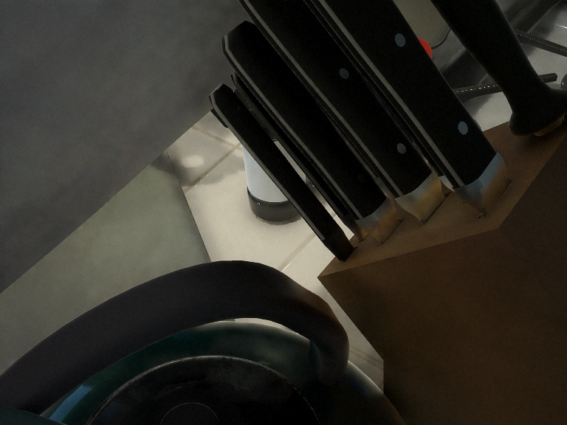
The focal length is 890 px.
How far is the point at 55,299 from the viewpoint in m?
0.564

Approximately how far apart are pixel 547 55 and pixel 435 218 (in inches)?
20.04

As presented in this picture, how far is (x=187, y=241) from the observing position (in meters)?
0.624

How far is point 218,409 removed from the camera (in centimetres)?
42.2

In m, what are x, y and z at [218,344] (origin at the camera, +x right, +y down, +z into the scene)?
(-0.035, 0.070, 0.471)

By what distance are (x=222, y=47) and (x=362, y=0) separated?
83 mm

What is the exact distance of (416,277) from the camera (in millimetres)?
391

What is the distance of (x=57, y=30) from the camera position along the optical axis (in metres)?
0.353

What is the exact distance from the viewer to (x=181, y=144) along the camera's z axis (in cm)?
72.9

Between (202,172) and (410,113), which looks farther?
(202,172)

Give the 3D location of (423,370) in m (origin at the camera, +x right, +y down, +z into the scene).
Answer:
(0.068, 0.077, 0.435)

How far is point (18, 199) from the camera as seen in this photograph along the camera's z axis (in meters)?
0.374

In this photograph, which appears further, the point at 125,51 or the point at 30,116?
the point at 125,51

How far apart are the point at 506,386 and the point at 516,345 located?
0.031 m

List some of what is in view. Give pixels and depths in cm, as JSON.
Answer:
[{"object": "sharpening steel", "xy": [481, 41], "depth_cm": 37.7}, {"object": "kitchen knife", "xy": [270, 160], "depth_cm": 42.0}, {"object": "kettle", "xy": [157, 331], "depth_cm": 32.8}]

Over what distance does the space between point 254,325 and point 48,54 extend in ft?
0.661

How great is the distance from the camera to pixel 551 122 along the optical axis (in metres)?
0.381

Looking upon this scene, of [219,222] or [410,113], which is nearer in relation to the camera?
[410,113]
